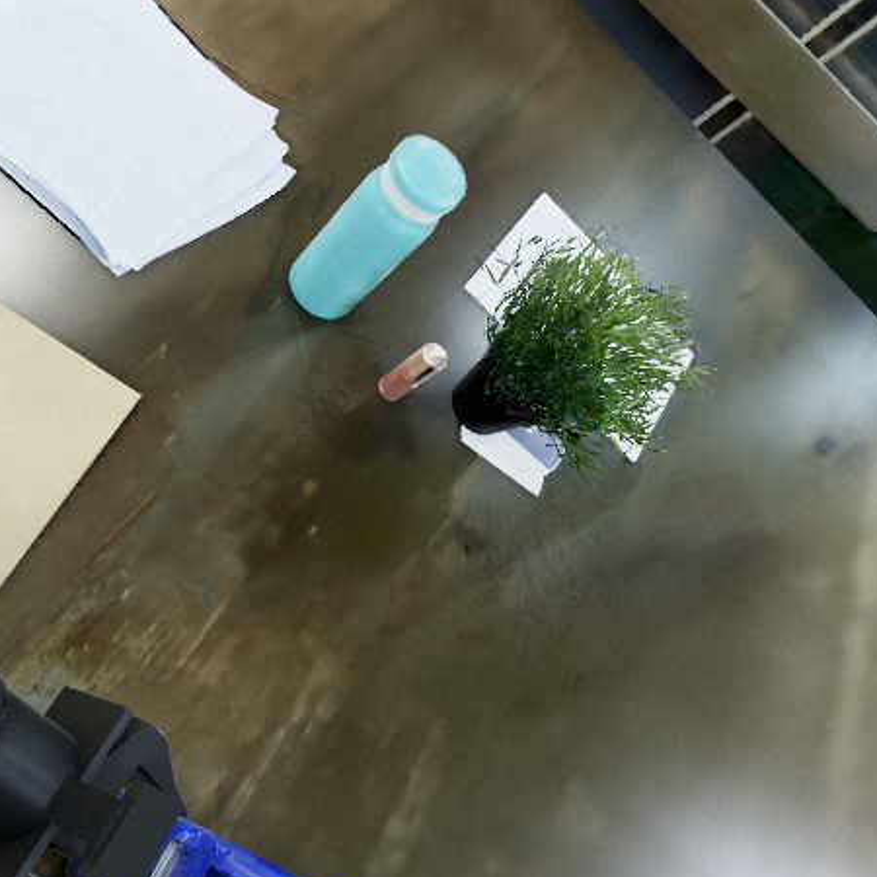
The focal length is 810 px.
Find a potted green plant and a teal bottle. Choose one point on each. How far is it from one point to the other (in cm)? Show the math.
Potted green plant: pixel (495, 390), depth ≈ 71.1 cm
Teal bottle: pixel (332, 289), depth ≈ 71.7 cm
Difference across the image ≈ 17.0 cm
Depth difference = 71.7 − 71.1 = 0.6 cm
Distance = √(difference across the image² + depth difference²) = √(17.0² + 0.6²) = 17.0 cm
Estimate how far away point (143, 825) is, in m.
0.36
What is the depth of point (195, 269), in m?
0.71
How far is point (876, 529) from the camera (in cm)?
110.8
